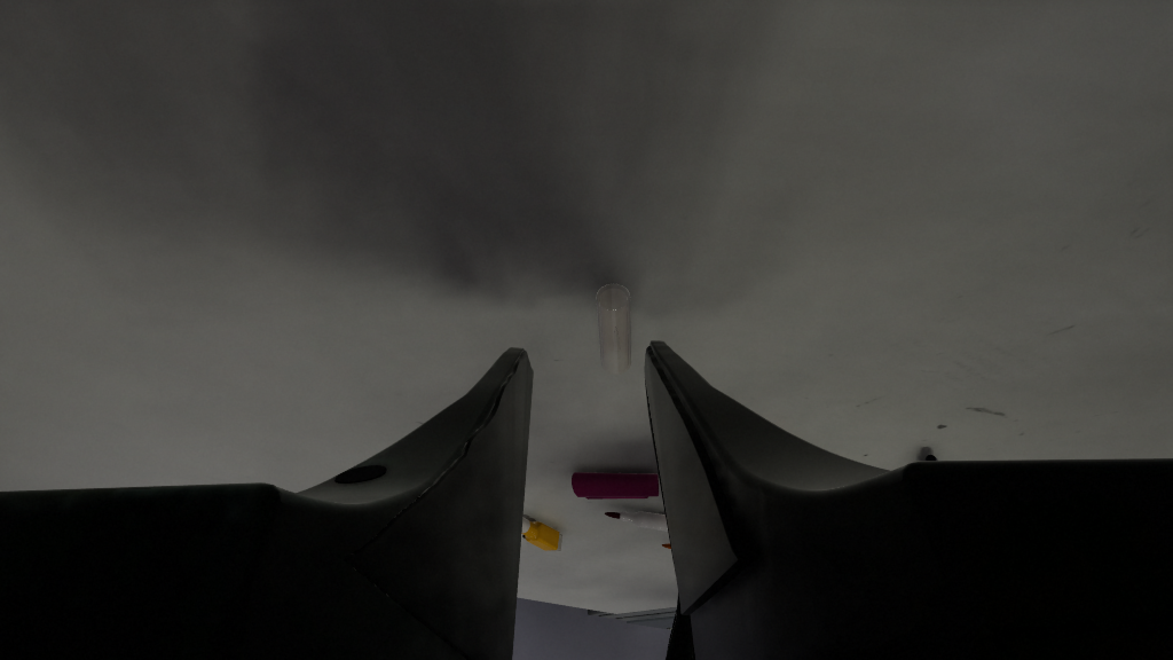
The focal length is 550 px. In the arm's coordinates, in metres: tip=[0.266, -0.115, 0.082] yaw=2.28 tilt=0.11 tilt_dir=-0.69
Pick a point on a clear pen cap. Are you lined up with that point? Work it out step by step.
Clear pen cap: at (618, 301)
Going straight down, the gripper lands at: (593, 282)
Offset right in the image ≈ 0.008 m
Offset up in the image ≈ 0.001 m
Image right, in the arm's axes = (cos(yaw), sin(yaw)) = (cos(2.28), sin(2.28)) = (-0.651, 0.759)
Image up, in the arm's axes = (-sin(yaw), cos(yaw)) = (-0.759, -0.651)
Move = offset right × image right + offset up × image up = 0.008 × (-0.651, 0.759) + 0.001 × (-0.759, -0.651) = (-0.006, 0.005) m
Target = tip + move = (0.266, -0.115) + (-0.006, 0.005) = (0.260, -0.110) m
Distance to move = √((-0.006)² + 0.005²) = 0.008 m
Lined up (within 0.02 m)? 0.008 < 0.02, so yes
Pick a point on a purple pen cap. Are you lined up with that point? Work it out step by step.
Purple pen cap: at (639, 486)
Going straight down, the gripper lands at: (593, 282)
Offset right in the image ≈ 0.020 m
Offset up in the image ≈ -0.147 m
Image right, in the arm's axes = (cos(yaw), sin(yaw)) = (cos(2.28), sin(2.28)) = (-0.651, 0.759)
Image up, in the arm's axes = (-sin(yaw), cos(yaw)) = (-0.759, -0.651)
Move = offset right × image right + offset up × image up = 0.020 × (-0.651, 0.759) + (-0.147) × (-0.759, -0.651) = (0.099, 0.111) m
Target = tip + move = (0.266, -0.115) + (0.099, 0.111) = (0.365, -0.004) m
Distance to move = √(0.099² + 0.111²) = 0.149 m
Lined up (within 0.02 m)? 0.149 ≥ 0.02, so no
